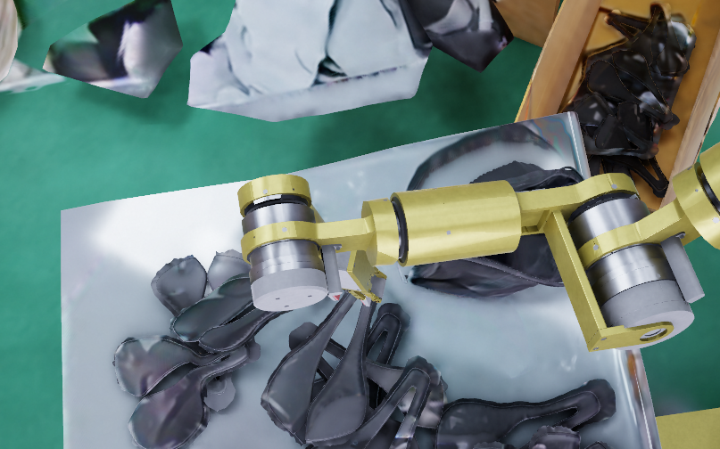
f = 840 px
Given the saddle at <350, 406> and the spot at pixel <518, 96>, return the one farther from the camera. the spot at pixel <518, 96>
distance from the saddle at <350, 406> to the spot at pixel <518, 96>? 123cm
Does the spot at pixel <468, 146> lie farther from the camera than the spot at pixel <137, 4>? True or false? false
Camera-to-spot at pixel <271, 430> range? 120cm
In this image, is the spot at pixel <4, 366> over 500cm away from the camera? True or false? false
